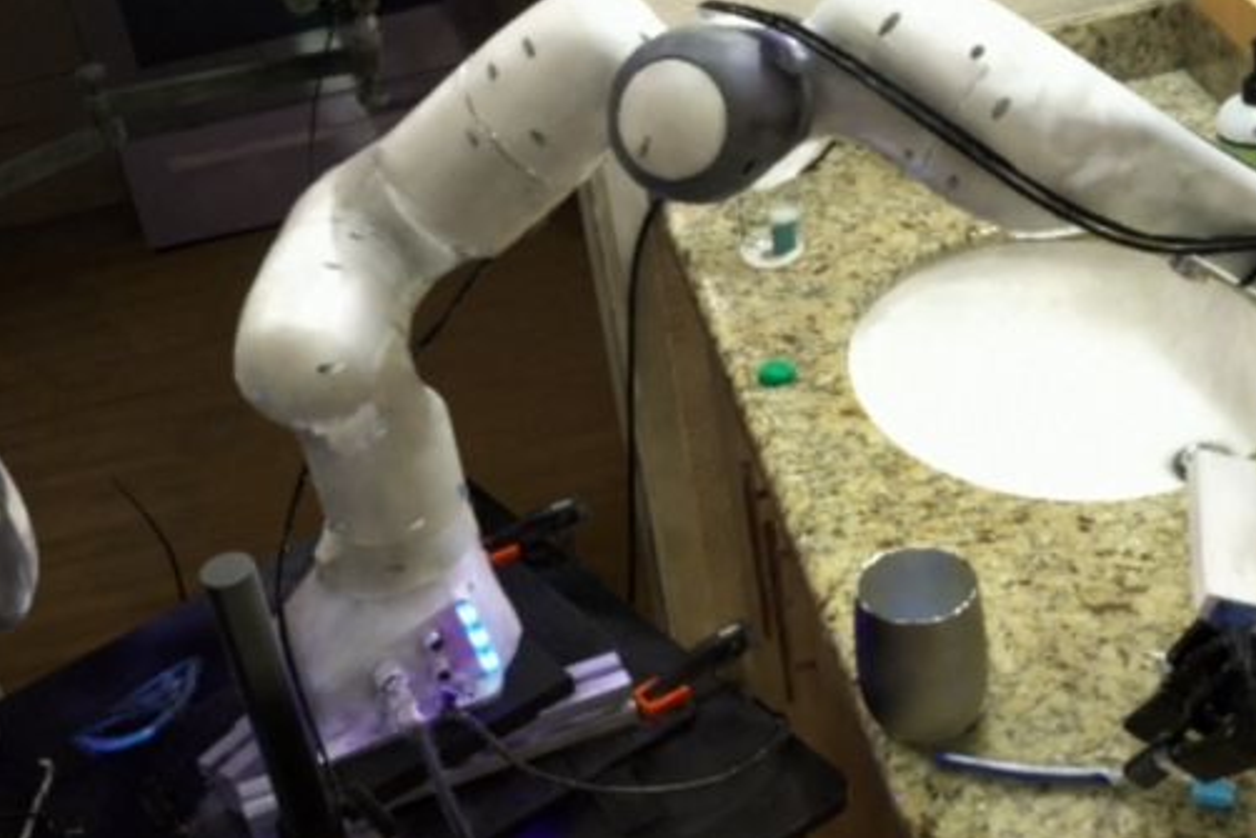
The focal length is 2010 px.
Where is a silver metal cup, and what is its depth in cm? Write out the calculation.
Position in the image: (904, 606)
Opposite edges: (920, 545), (920, 740)
Apparent span = 740 - 545 = 195 px
Actual span ≈ 12.8 cm
Distance from the camera = focal length * actual span / apparent span = 2010 * 12.8 / 195 = 131.9 cm
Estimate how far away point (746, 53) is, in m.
1.143
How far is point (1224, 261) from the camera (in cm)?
119.2
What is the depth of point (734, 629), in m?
1.583
